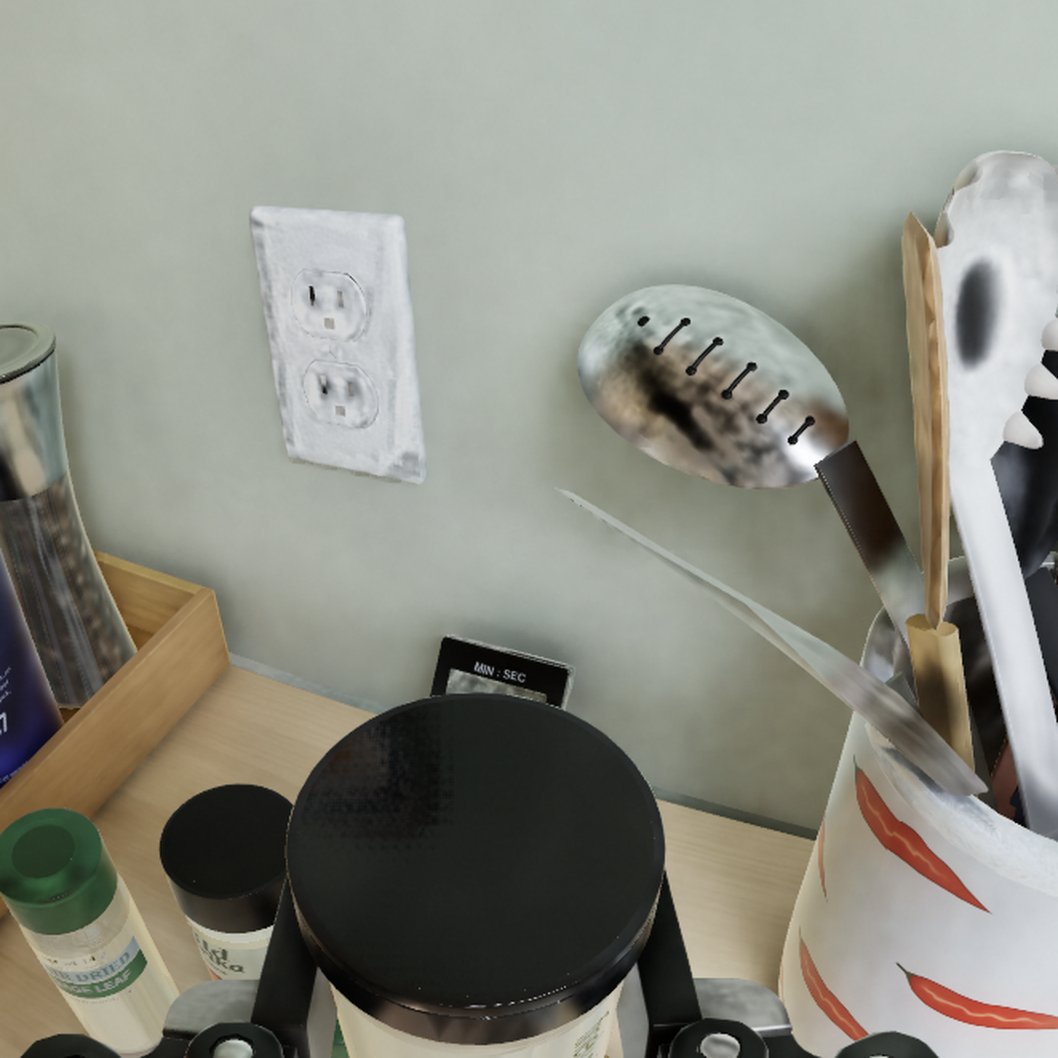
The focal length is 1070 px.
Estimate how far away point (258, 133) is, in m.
0.384
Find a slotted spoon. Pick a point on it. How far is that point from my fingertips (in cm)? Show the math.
Where the fingertips would meet: pixel (476, 896), depth ≈ 15.8 cm
Slotted spoon: pixel (646, 357), depth ≈ 31.0 cm
Ahead = object depth - fingertip depth = 31.0 - 15.8 = 15.2 cm
Right of the fingertips ≈ 5.1 cm
Down from the fingertips ≈ -10.2 cm
Straight-line distance = √(ahead² + right² + down²) = √(15.2² + 5.1² + (-10.2)²) = 19.0 cm
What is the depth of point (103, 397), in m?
0.503
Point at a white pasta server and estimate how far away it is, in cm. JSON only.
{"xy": [1002, 330], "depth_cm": 27.9}
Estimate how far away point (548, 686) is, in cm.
43.3
